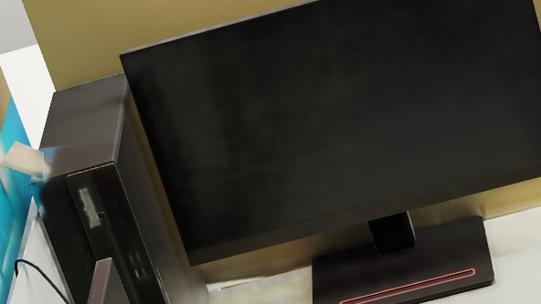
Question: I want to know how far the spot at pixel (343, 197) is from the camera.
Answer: 2.20 m

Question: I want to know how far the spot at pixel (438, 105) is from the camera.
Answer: 2.15 m

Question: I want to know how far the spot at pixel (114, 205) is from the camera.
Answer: 2.02 m

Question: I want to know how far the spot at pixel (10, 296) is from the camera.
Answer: 2.01 m

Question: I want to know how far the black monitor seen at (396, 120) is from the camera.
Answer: 2.16 m

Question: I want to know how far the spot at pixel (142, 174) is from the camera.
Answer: 2.15 m

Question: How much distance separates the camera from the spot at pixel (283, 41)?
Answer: 2.13 m

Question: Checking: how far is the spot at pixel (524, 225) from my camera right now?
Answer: 2.32 m

